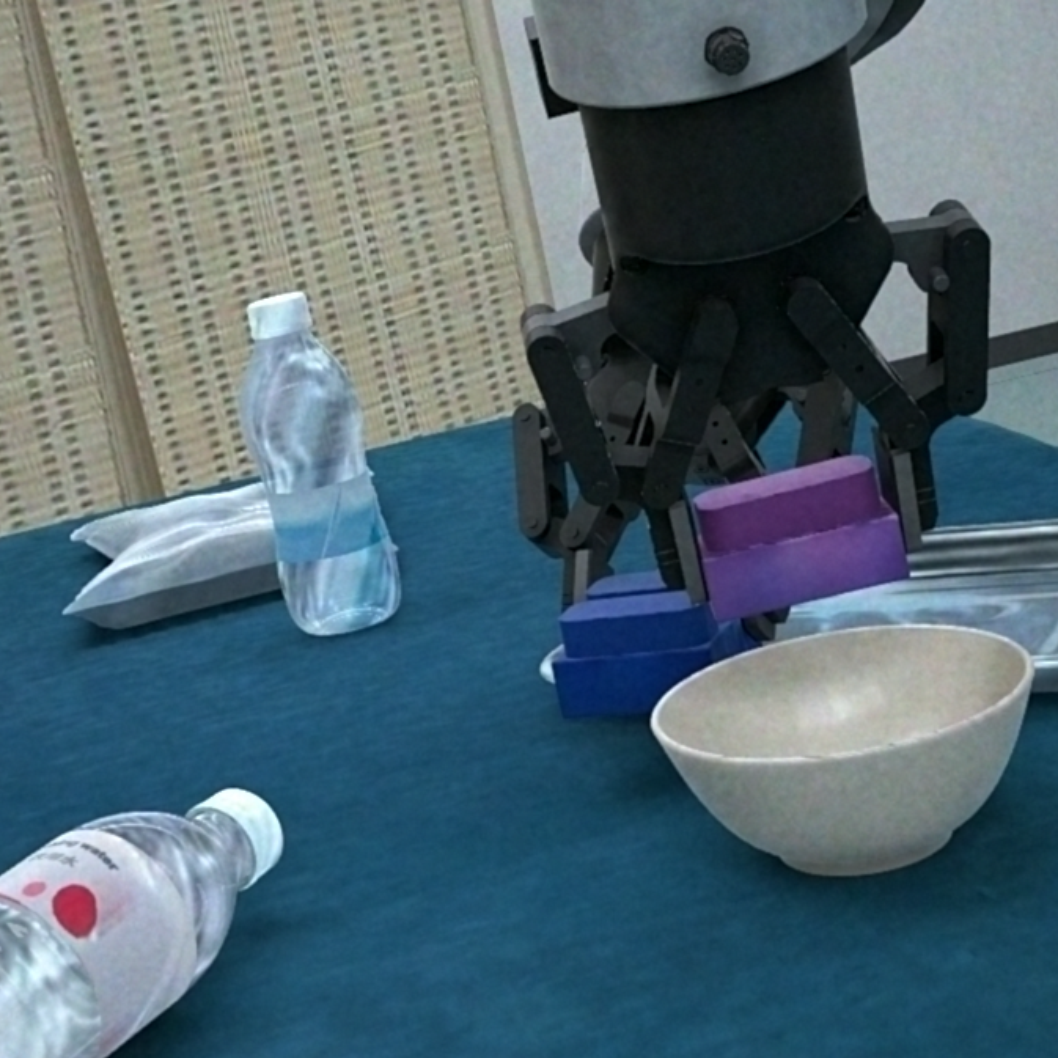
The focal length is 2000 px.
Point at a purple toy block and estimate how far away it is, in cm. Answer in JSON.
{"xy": [771, 558], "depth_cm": 61.7}
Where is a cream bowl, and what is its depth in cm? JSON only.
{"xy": [797, 736], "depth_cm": 67.9}
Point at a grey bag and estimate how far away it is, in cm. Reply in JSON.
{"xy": [203, 573], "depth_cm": 112.5}
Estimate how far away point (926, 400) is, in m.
0.60
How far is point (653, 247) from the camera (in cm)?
55.0
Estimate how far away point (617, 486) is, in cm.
60.3
